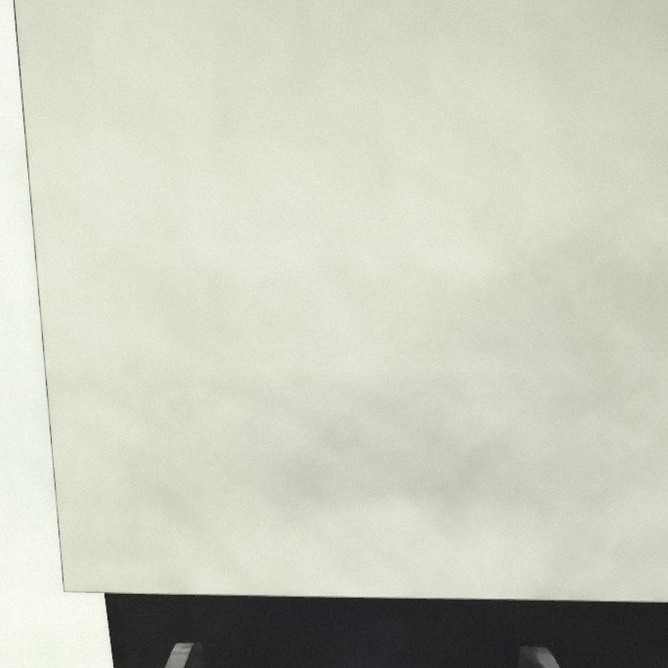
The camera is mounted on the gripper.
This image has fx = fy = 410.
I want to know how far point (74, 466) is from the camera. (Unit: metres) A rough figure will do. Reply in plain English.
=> Measured from the camera, point (74, 466) is 0.10 m away.
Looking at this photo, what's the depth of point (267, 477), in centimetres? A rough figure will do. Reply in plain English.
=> The z-distance from the camera to point (267, 477) is 10 cm.
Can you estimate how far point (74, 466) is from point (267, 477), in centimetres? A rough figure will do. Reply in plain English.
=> Point (267, 477) and point (74, 466) sit about 5 cm from each other.
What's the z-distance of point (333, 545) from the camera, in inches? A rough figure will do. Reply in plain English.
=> From where the picture was taken, point (333, 545) is about 4 in away.
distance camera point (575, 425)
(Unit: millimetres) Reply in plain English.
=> The estimated depth of point (575, 425) from the camera is 101 mm.
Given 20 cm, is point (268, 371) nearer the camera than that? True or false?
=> true
